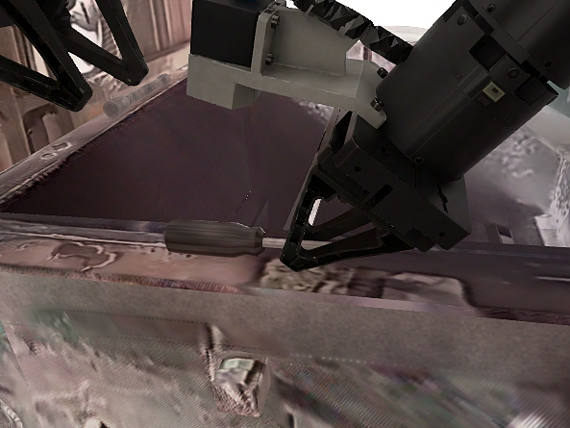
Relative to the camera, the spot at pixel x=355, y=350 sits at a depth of 32.0 cm.
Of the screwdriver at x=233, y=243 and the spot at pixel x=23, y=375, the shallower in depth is the screwdriver at x=233, y=243.
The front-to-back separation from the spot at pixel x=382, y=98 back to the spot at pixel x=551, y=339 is 6.5 cm.
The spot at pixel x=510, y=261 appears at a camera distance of 28.0 cm.
